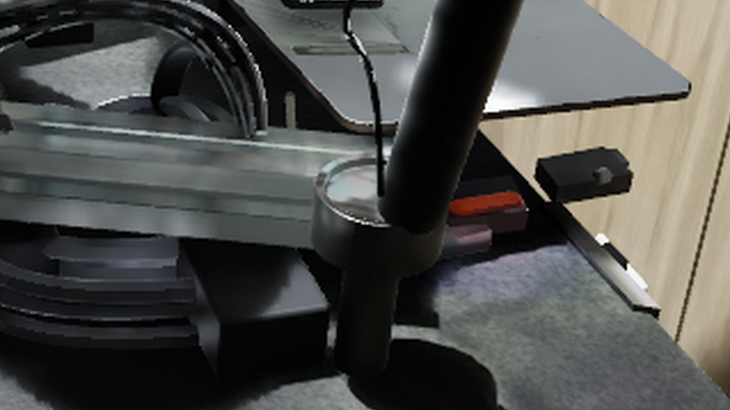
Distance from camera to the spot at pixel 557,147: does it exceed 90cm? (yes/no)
Yes
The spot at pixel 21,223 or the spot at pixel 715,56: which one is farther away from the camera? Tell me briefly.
The spot at pixel 715,56, by depth.
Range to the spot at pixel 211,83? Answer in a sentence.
That's 91.9cm.
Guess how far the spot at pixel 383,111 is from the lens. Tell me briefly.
Somewhere near 75.5cm.
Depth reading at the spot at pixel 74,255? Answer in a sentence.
The spot at pixel 74,255 sits about 72.7cm away.
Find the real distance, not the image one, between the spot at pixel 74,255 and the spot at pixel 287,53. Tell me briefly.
~14.8cm
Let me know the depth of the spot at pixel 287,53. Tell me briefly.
About 79.2cm from the camera.
